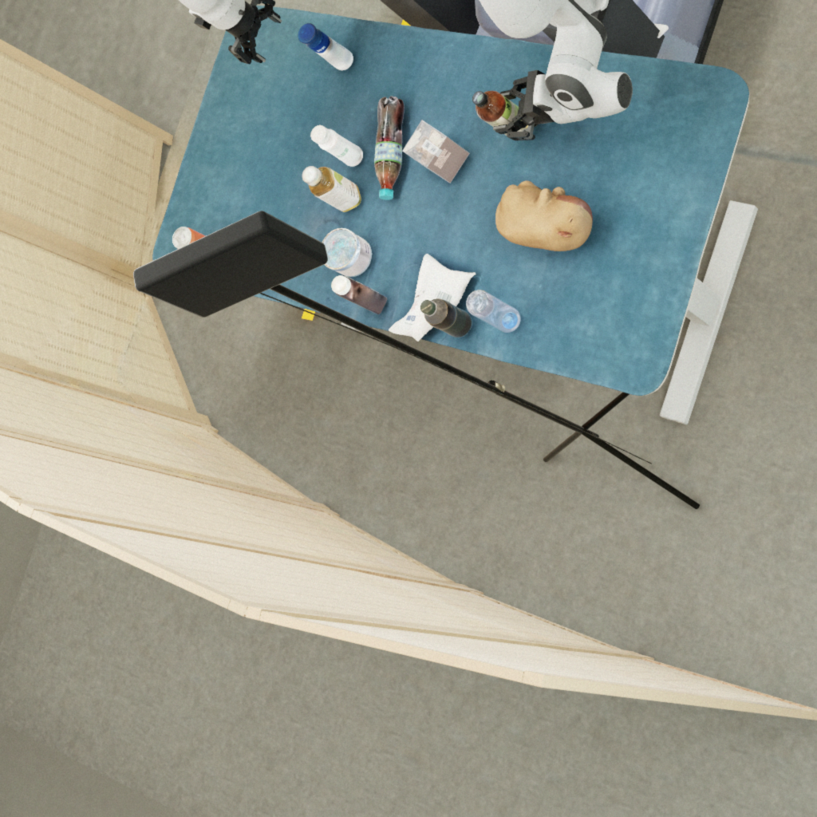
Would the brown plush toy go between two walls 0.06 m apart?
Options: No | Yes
No
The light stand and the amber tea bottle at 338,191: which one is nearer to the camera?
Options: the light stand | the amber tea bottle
the light stand
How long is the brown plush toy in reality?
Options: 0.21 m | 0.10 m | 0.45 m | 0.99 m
0.21 m
